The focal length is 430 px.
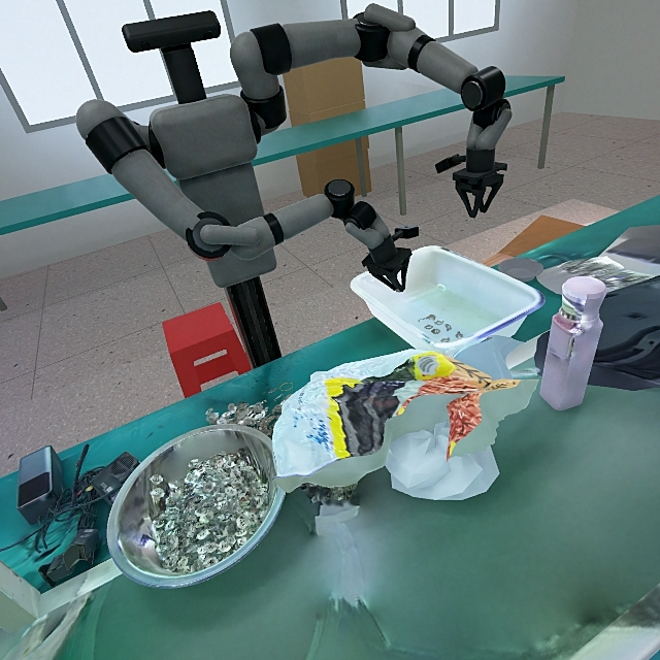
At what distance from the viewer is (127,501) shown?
2.184 ft

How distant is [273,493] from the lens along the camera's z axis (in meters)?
0.64

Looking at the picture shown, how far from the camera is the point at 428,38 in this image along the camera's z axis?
84.6 centimetres

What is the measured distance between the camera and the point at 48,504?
738 mm

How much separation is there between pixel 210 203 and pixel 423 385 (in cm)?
63.2

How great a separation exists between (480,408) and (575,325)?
0.700 ft

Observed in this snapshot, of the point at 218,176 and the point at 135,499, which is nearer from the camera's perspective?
the point at 135,499

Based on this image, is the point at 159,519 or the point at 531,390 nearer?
the point at 531,390

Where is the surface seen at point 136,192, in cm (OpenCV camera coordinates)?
(-35.0, -24.9, 77.0)

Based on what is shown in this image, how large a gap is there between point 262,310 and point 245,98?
574mm

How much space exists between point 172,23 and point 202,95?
125 mm

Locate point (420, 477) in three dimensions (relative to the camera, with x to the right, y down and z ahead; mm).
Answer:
(133, 218, 626)

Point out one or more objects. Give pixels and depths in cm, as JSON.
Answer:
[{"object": "metal bowl", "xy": [170, 463], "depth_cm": 73.7}, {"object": "grey rectangular box", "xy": [48, 473], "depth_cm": 76.5}, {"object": "crumpled white sack", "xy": [448, 398], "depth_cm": 63.2}, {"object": "pink water bottle", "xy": [582, 329], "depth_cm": 64.9}]

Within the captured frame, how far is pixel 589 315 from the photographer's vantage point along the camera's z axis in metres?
0.64

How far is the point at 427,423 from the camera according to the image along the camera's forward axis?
2.162 feet

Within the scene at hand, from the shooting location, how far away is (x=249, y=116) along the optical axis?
0.89m

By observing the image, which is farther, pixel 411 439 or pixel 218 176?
pixel 218 176

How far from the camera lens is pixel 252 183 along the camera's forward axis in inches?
38.49
